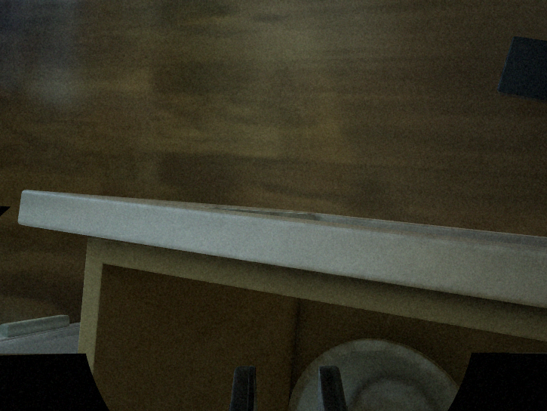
1. What move in the plane normal to the approach direction makes the tool tip face the point at (172, 254) head-on? Use metres. Reply in plain English.
You'd go 0.053 metres left and 0.016 metres up.
2. How far left or right should I steer the arm to line up with the point at (447, 347)? Use metres. Reply in plain English.
That's 0.125 metres right.
3. How far away from the fingertips is the point at (428, 230)? Use metres. Reply in plain English.
Close to 0.287 metres.
4. What is the remaining forward travel for the fingers to reach the point at (447, 347)? Use metres. Reply in plain English.
That'd be 0.251 metres.
5. Report the distance the point at (172, 254) lies ahead of the fingertips along the gripper's heading. Use metres. Reply in plain English.
Roughly 0.099 metres ahead of the tips.
